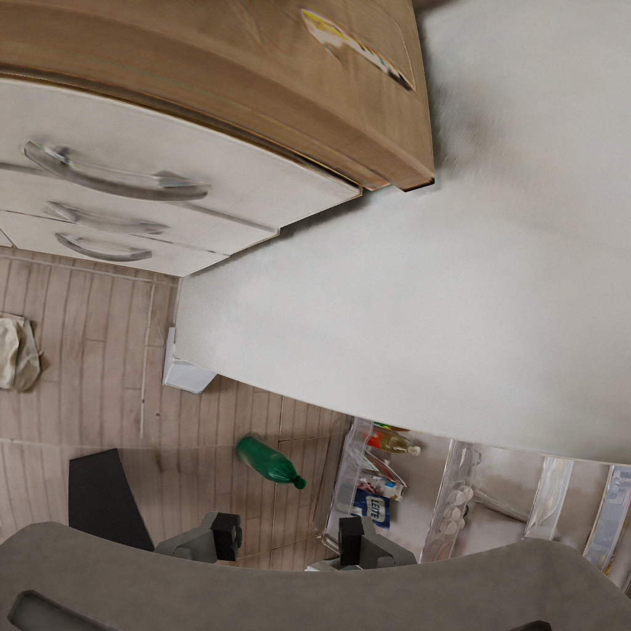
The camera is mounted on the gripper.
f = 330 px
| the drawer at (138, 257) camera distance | 46.5 cm |
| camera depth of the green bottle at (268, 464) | 80.1 cm |
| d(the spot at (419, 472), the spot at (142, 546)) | 85.5 cm |
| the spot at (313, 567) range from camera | 109.1 cm |
